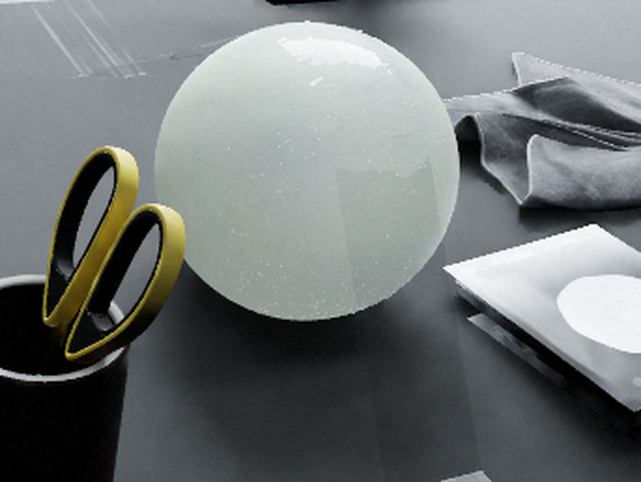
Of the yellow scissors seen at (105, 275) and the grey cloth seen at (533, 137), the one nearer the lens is the yellow scissors.
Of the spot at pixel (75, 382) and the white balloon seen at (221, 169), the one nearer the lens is the spot at pixel (75, 382).
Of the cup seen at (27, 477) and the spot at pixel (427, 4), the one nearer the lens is the cup seen at (27, 477).
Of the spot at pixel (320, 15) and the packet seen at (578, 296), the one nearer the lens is the packet seen at (578, 296).
